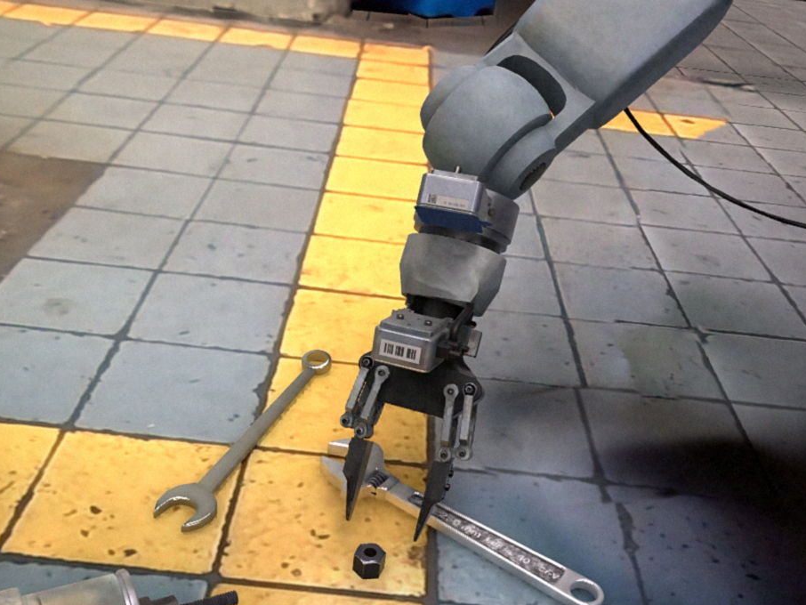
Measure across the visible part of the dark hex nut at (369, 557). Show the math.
Real size ≈ 2.6 cm
Edges: (367, 579), (371, 542)
Size in the image = √((371 - 367)² + (579 - 542)²) = 37 px
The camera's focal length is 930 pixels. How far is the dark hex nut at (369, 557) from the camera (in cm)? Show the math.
Distance from the camera = focal length · real size / size in the image = 930 · 2.6 / 37 = 65.4 cm
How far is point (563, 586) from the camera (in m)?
0.668
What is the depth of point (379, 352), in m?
0.613
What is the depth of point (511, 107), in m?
0.651
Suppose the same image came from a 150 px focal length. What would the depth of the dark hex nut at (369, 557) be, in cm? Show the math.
Distance from the camera = focal length · real size / size in the image = 150 · 2.6 / 37 = 10.5 cm
